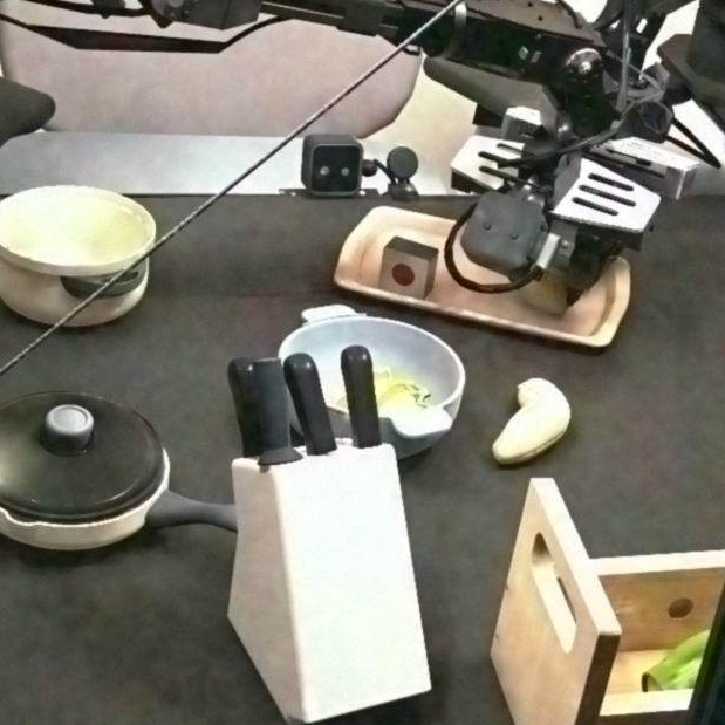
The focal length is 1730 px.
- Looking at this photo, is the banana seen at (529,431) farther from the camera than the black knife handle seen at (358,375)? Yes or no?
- Yes.
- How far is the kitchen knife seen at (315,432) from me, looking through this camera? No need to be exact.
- 90 cm.
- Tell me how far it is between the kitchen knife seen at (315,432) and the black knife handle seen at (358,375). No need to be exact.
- 4 cm.
